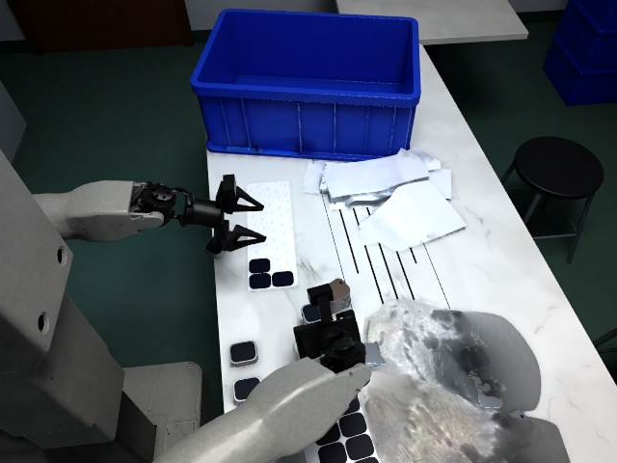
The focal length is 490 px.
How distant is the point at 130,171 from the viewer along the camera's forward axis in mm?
2485

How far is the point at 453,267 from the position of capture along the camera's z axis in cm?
118.9

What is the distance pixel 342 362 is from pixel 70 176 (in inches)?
84.94

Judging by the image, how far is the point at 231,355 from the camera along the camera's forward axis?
1.046 meters

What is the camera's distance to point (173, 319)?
196.4cm

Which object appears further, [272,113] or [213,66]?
[213,66]

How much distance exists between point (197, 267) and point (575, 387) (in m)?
1.521

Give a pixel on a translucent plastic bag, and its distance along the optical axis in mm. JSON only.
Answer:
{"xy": [494, 355], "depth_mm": 1019}

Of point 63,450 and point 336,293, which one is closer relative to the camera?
point 336,293

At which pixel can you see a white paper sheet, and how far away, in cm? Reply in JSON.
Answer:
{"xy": [419, 216], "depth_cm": 125.8}

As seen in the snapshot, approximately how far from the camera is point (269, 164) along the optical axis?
4.688ft

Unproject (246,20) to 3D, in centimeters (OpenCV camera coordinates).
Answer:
(-19.1, -64.9, 153.3)

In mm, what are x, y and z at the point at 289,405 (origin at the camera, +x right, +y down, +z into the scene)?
(-26, 243, 691)

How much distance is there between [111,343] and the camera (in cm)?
191.0

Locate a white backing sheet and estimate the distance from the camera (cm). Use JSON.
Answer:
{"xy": [274, 196], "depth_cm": 134.9}

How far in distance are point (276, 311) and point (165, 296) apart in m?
1.034

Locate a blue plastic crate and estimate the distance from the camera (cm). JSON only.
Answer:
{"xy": [330, 66], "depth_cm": 162.0}

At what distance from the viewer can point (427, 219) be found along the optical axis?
1.255 meters

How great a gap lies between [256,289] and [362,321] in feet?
0.850

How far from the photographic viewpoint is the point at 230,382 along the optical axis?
40.66 inches
